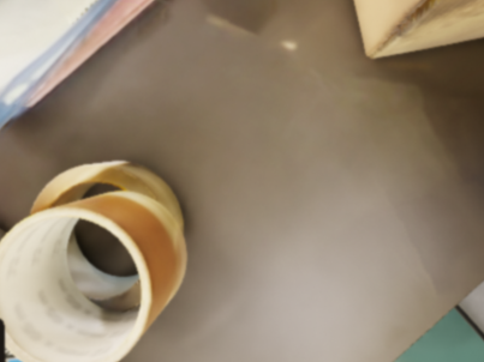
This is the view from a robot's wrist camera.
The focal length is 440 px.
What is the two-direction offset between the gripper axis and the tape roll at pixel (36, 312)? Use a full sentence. The in-plane displacement from the gripper axis to the tape roll at pixel (36, 312) amounts to 12.2 centimetres left and 7.4 centimetres down.
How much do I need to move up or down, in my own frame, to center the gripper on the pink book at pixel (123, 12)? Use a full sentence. To line the gripper up with the pink book at pixel (123, 12) in its own frame, it must move 11.5 centimetres up.
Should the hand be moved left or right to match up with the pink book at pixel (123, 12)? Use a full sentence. With respect to the fingers, the pink book at pixel (123, 12) is located on the left.
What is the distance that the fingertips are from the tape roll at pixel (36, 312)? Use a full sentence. The distance from the fingertips to the tape roll at pixel (36, 312) is 22.2 centimetres.
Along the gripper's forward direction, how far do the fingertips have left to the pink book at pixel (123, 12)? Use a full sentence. Counting only the direction the gripper points, the pink book at pixel (123, 12) is ahead of the jaw tips by 26.6 centimetres.
